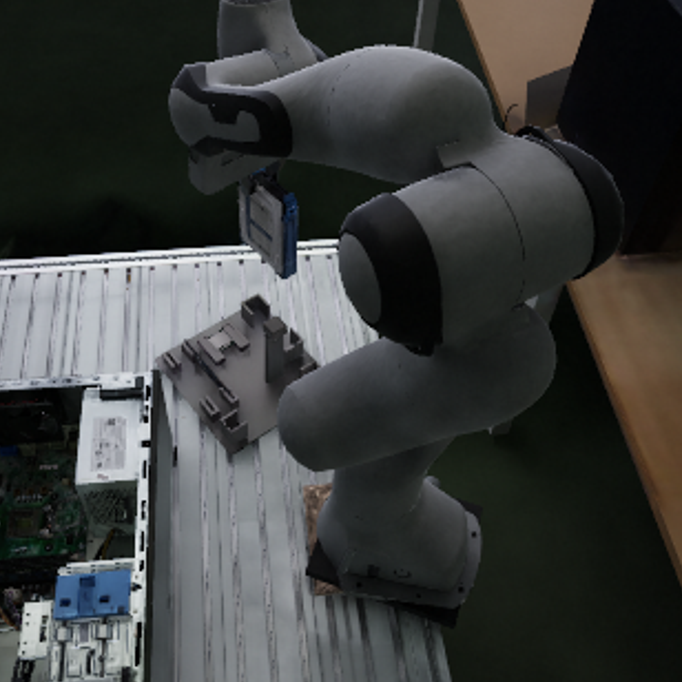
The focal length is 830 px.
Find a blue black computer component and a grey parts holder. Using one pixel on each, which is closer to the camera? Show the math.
Blue black computer component: pixel (271, 202), depth ≈ 112.1 cm
Grey parts holder: pixel (275, 355), depth ≈ 127.6 cm
Depths: 112.1 < 127.6
Closer: blue black computer component
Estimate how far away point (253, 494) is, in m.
1.201
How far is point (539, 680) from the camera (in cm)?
179.3
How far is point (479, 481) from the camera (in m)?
2.107
